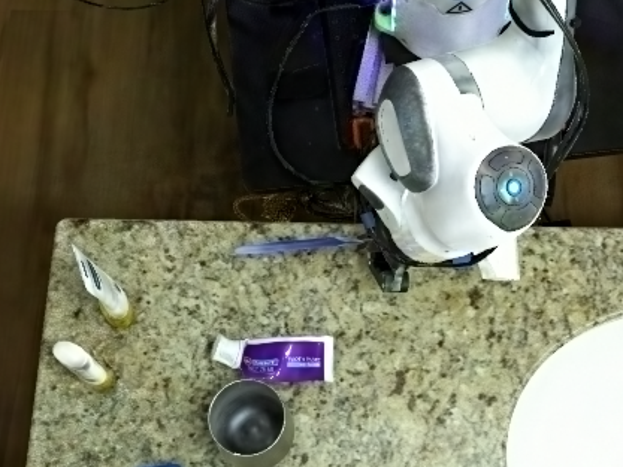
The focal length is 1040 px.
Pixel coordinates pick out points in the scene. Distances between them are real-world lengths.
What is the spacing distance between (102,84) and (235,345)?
125.3 centimetres

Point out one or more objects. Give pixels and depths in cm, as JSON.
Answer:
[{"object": "gray cup", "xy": [248, 411], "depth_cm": 115.2}, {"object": "purple toothpaste", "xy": [283, 358], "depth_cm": 115.9}, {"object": "toothbrush", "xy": [333, 240], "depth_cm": 118.8}, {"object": "white tube", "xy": [67, 352], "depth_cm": 107.0}]

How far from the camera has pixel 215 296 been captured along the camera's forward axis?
120.5 centimetres

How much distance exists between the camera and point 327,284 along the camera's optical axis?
47.42 inches

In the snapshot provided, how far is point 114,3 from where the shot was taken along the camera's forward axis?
7.653 ft

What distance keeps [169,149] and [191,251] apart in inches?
39.86

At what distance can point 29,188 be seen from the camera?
7.181ft

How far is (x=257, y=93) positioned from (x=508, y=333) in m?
0.491

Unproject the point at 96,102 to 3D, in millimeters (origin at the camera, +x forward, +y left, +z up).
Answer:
(2251, 463, 283)

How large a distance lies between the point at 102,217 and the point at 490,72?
1.393 meters

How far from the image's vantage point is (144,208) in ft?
7.096

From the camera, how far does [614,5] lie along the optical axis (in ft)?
4.742

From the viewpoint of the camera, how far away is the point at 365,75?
1360mm

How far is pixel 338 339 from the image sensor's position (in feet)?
3.877

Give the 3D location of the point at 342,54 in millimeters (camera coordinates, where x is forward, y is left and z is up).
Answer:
(1422, -43, 244)
